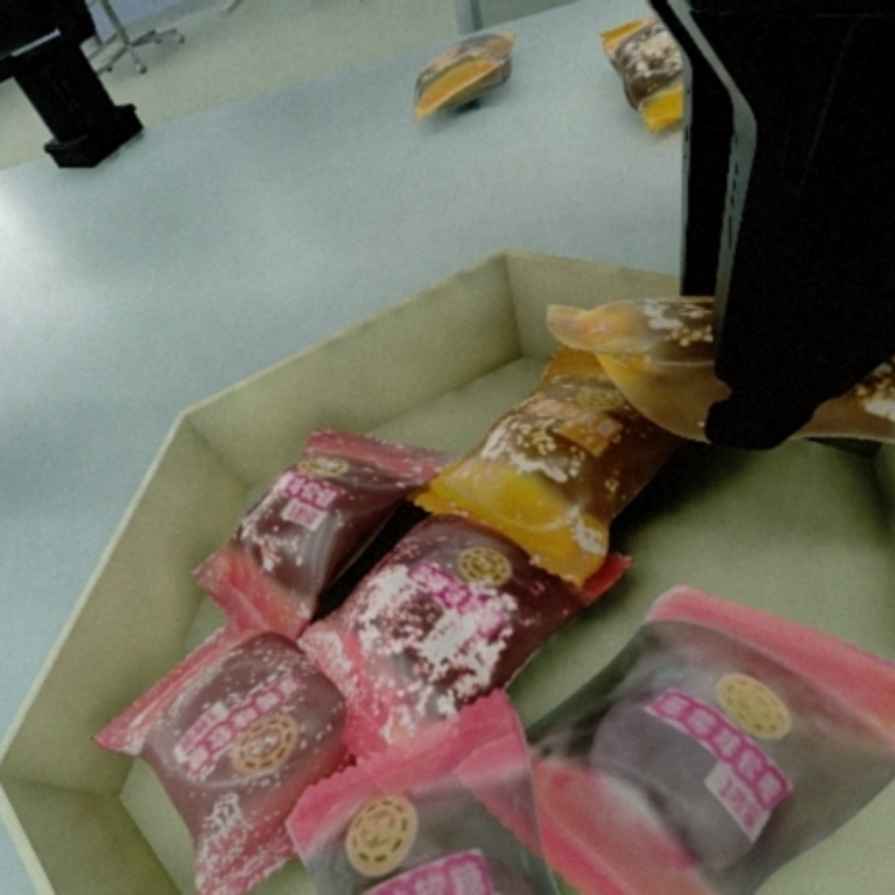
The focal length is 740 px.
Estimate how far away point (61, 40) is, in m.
0.553
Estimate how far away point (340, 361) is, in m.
0.235
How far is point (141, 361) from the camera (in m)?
0.348
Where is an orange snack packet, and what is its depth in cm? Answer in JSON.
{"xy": [647, 371], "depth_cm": 11.7}
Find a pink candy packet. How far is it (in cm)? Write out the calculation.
Location: (245, 753)
Edges: (176, 812), (329, 679)
Apparent size = sqrt((329 - 176)^2 + (812 - 679)^2) = 203 px
True size ≈ 4.1 cm
Distance from the camera = focal length * true size / apparent size = 740 * 4.1 / 203 = 14.9 cm
